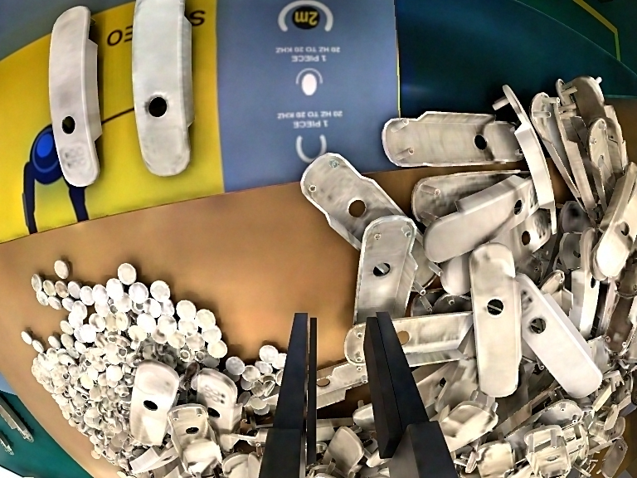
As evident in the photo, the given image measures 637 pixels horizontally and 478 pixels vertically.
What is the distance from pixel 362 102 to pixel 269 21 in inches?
2.34

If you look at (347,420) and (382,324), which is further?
(347,420)

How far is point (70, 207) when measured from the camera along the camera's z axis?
0.398ft

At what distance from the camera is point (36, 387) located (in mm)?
149

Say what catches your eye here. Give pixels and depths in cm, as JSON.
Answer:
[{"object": "white elongated plastic casing", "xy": [162, 137], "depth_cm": 11.1}]

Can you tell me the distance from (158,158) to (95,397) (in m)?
0.17

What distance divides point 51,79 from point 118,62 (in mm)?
36

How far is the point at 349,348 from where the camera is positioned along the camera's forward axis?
0.473 ft

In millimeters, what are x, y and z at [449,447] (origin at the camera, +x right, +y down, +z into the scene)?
(79, 126, 136)

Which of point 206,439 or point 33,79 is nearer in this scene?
point 33,79

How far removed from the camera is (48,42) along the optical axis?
0.09 m

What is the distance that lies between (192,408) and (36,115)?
0.611 feet

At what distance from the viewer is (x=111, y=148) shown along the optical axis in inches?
4.61

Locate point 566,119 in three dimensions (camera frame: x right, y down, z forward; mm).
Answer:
(153, -73, 128)

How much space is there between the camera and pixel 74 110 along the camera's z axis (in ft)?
0.31

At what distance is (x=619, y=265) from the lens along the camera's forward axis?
0.357ft

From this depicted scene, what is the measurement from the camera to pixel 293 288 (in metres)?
0.15

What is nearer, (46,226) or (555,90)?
(46,226)
